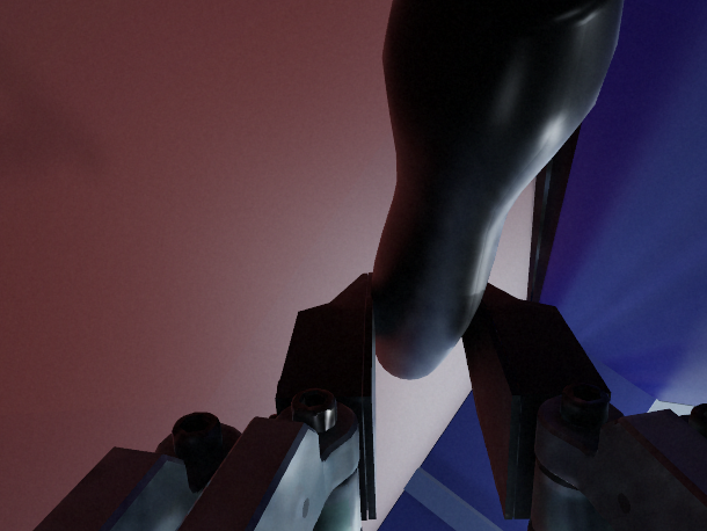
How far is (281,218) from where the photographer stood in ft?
2.766

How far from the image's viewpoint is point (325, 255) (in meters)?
1.051

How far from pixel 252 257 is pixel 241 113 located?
0.246 m

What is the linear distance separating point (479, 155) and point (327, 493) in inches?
1.68

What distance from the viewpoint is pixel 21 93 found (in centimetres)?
42.6

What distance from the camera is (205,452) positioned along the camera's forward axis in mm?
66

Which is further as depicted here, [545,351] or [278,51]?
[278,51]

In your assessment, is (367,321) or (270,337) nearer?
(367,321)

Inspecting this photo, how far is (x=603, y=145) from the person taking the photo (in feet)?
5.562

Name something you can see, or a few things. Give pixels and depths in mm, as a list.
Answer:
- black handle (476,55): 35 mm

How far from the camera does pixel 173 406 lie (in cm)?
88.9

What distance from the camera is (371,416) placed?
80 mm

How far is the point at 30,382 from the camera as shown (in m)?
0.601

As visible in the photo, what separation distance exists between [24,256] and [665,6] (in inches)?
41.53

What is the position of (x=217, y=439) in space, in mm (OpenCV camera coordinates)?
(-15, 19, 67)

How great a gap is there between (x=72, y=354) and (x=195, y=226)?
0.182 meters

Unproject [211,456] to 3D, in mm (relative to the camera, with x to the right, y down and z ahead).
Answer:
(-15, 21, 67)

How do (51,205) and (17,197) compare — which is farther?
(51,205)
